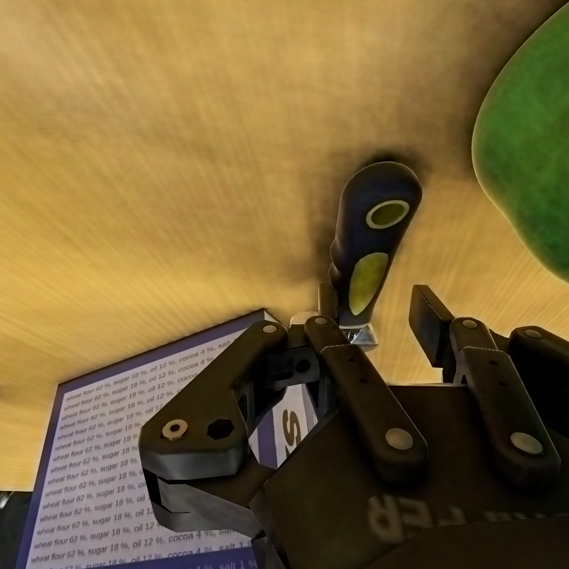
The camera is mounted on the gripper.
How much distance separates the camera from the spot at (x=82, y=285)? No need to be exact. 0.16 metres
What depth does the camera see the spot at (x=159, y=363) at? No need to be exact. 0.21 metres
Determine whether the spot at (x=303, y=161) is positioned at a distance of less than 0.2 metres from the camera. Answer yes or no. Yes
